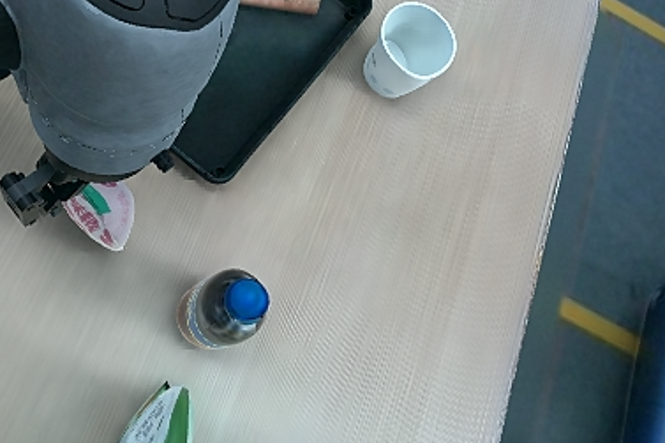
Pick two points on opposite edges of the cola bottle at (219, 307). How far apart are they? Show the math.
Actual size ≈ 5.9 cm
Endpoints: (210, 275), (230, 345)
Size in pixels = √((230 - 210)² + (345 - 275)²) = 73 px
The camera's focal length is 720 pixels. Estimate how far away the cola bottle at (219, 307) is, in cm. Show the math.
Depth = focal length · actual size / size in pixels = 720 · 5.9 / 73 = 58.2 cm
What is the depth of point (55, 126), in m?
0.352
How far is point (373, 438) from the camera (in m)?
0.681
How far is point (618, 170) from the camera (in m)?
1.744
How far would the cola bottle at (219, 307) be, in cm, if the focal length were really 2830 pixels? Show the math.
Depth = focal length · actual size / size in pixels = 2830 · 5.9 / 73 = 228.7 cm
